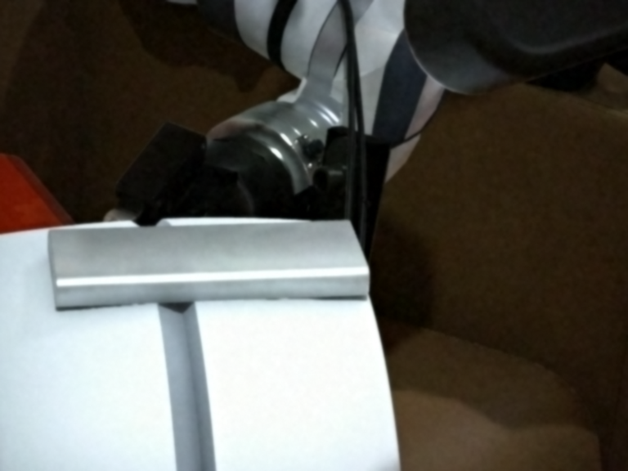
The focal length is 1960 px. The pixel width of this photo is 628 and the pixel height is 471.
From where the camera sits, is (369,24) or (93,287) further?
(369,24)

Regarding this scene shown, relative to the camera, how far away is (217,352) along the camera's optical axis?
21.20 inches

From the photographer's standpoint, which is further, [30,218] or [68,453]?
[30,218]

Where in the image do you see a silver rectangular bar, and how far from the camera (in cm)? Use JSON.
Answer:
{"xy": [100, 261], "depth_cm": 55.1}

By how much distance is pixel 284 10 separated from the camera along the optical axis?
124.6 centimetres

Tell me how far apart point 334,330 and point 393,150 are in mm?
770

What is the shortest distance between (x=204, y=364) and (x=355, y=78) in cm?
66.1

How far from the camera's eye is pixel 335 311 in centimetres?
55.7

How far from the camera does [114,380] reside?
52.9 cm

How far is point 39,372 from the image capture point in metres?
0.53

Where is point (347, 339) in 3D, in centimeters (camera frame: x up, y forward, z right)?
(-2.9, 54.9, 0.9)

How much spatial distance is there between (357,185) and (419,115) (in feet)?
0.37

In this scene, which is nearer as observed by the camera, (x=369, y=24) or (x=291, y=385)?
(x=291, y=385)

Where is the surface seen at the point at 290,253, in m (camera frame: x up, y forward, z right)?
(-0.005, 0.562, -0.007)

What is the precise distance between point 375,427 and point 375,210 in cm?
65.5

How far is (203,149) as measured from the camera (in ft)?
3.74

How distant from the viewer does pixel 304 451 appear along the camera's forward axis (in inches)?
20.74

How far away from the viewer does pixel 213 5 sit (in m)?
1.27
